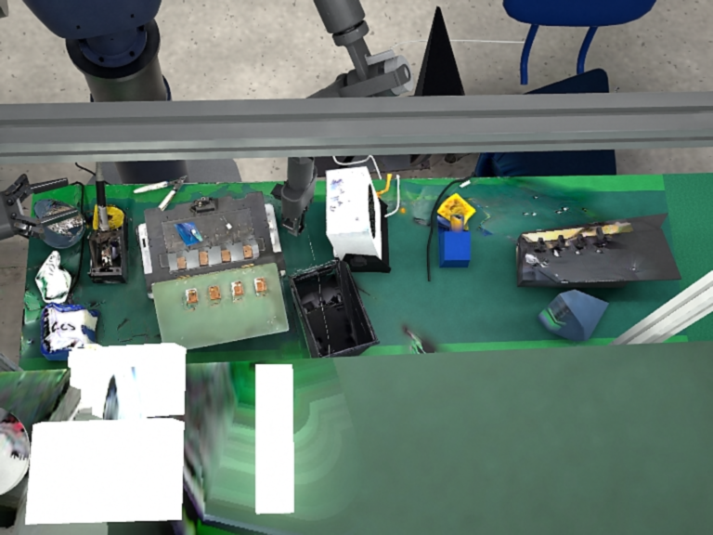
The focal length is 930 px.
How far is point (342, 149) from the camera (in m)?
0.851
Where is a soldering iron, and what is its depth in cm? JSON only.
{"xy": [98, 176], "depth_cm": 186.6}
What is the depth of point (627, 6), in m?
2.328
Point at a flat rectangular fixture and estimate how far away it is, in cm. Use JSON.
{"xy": [201, 295], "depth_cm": 183.4}
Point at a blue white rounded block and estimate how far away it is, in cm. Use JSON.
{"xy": [75, 319], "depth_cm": 182.8}
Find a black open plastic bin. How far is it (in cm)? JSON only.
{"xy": [342, 329], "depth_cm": 196.7}
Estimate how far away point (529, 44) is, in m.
2.496
